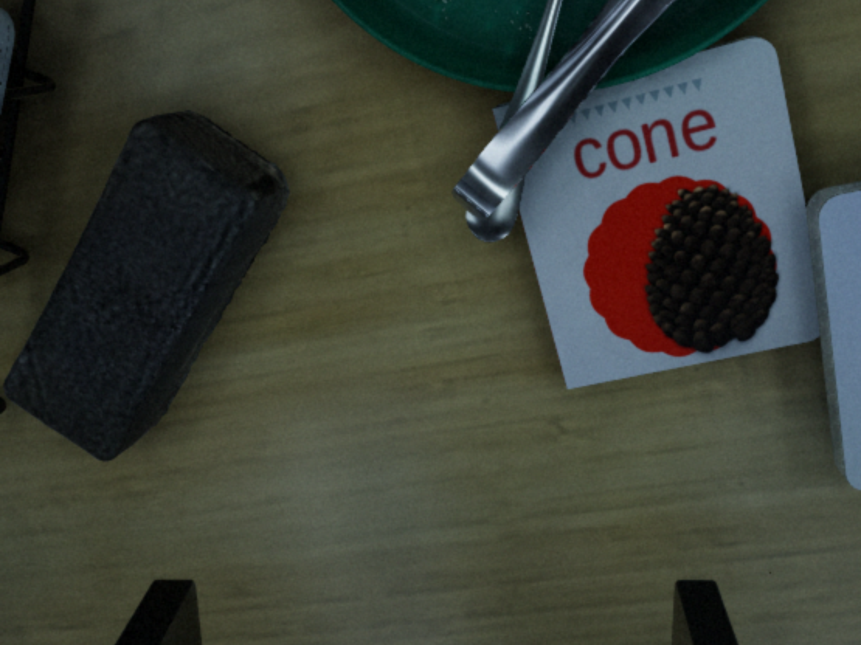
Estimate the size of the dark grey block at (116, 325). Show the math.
True size ~ 12.8 cm
Edges: (54, 431), (229, 133)
Apparent size = sqrt((229 - 54)**2 + (431 - 133)**2) = 346 px
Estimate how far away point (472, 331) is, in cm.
35.6
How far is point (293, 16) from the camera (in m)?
0.332
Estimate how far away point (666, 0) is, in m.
0.291
